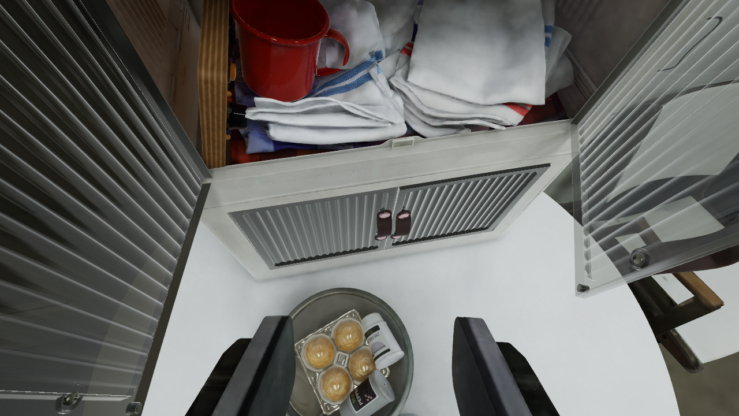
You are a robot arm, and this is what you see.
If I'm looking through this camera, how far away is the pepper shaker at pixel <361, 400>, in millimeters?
428 millimeters

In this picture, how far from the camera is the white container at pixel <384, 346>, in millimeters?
451 millimeters

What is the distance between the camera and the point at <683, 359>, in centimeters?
82.4 centimeters

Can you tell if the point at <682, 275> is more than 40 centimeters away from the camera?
yep

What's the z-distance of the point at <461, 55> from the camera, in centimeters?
34.9 centimeters

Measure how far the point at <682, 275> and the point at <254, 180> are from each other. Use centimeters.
94.5 centimeters

